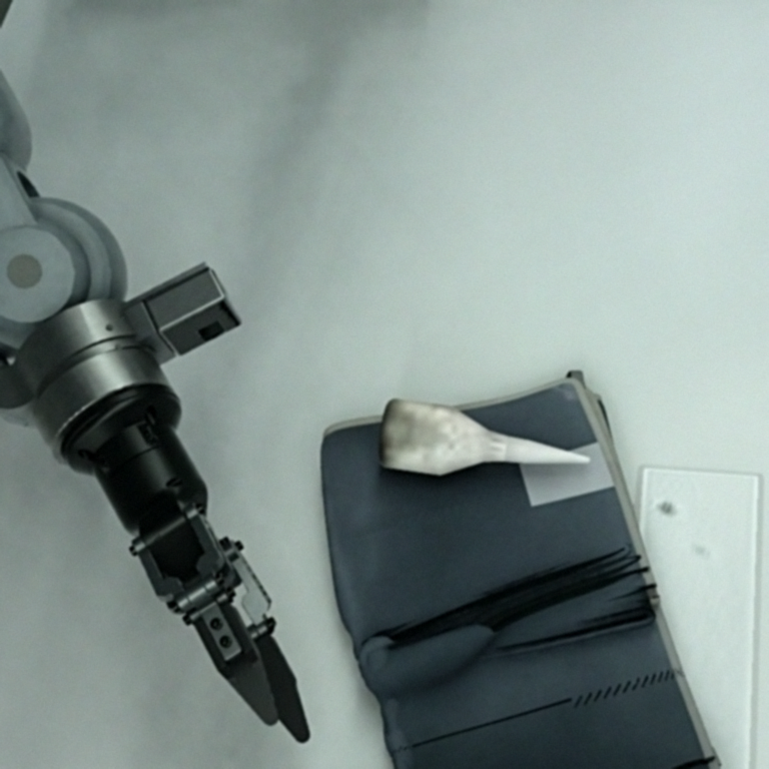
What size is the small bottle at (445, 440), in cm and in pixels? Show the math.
Actual size ≈ 7.7 cm
Opposite edges: (380, 431), (505, 449)
Apparent size = √((505 − 380)² + (449 − 431)²) = 126 px
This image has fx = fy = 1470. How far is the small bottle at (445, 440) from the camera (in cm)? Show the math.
Depth = focal length × actual size / apparent size = 1470 × 7.7 / 126 = 89.8 cm
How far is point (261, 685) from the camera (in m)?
0.704
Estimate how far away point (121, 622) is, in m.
0.921
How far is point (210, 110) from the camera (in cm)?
116.8
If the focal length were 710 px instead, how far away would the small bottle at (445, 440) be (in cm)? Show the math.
Depth = focal length × actual size / apparent size = 710 × 7.7 / 126 = 43.4 cm
